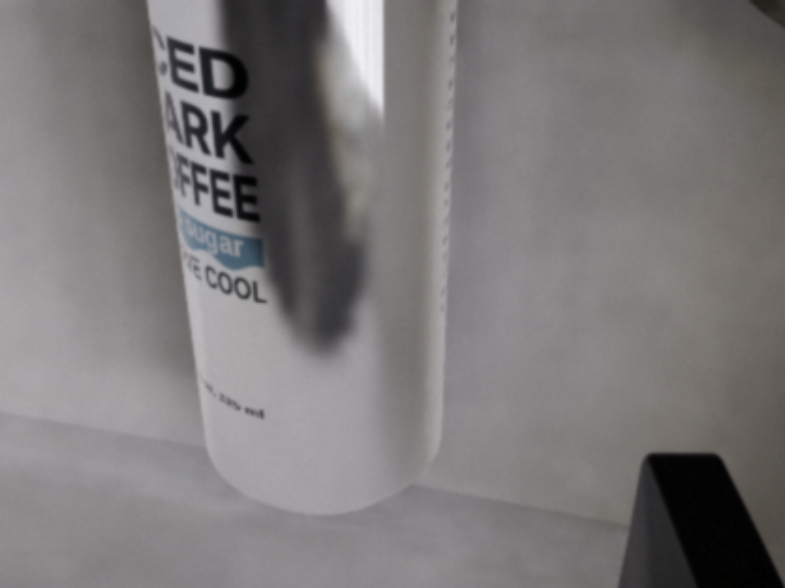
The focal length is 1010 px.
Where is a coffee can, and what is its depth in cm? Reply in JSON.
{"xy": [269, 108], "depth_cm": 17.0}
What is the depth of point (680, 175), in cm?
22.9
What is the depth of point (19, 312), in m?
0.271
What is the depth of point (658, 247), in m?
0.239
